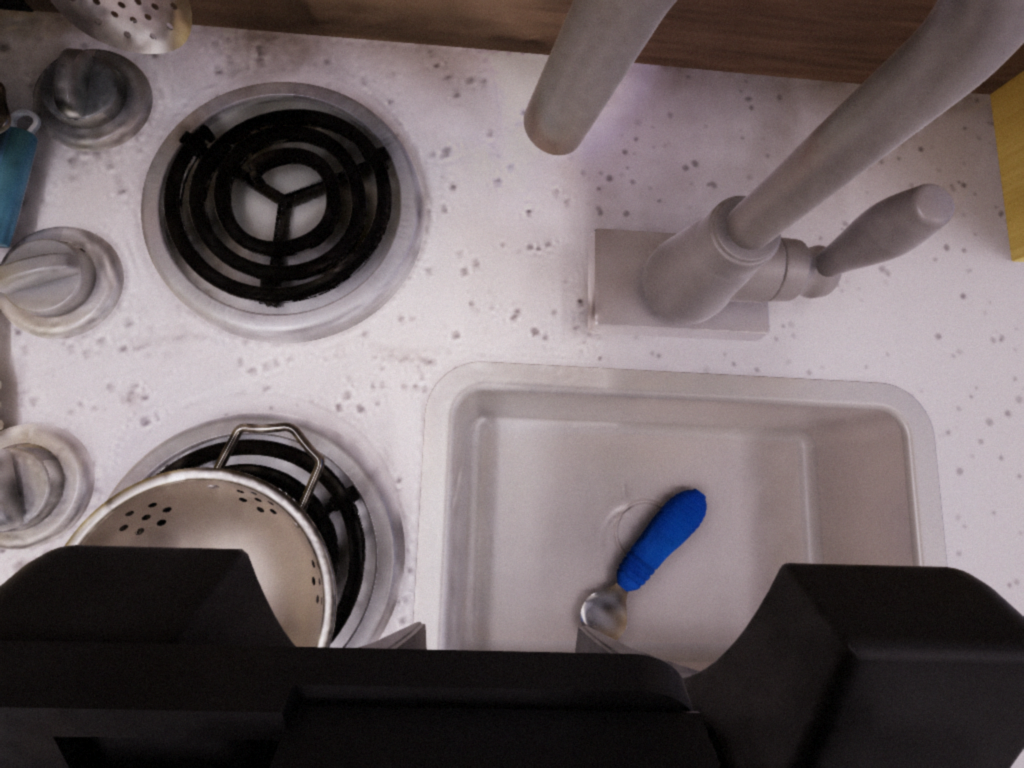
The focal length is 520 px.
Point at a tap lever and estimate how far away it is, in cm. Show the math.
Pixel: (866, 241)
Edge pixels: (871, 206), (896, 257)
Span in the image = √((896 - 871)² + (257 - 206)²) = 57 px
Actual span ≈ 2.1 cm
Distance from the camera = focal length × actual span / span in the image = 520 × 2.1 / 57 = 19.2 cm
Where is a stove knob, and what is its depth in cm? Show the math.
Pixel: (62, 284)
Edge pixels: (29, 312), (64, 242)
Span in the image = √((64 - 29)² + (312 - 242)²) = 78 px
Actual span ≈ 3.6 cm
Distance from the camera = focal length × actual span / span in the image = 520 × 3.6 / 78 = 24.0 cm
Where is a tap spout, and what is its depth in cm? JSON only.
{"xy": [931, 60], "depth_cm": 10.9}
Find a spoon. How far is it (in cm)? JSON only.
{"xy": [607, 622], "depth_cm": 30.1}
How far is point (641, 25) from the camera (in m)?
0.104
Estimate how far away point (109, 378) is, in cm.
24.2
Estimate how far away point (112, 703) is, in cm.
3.5
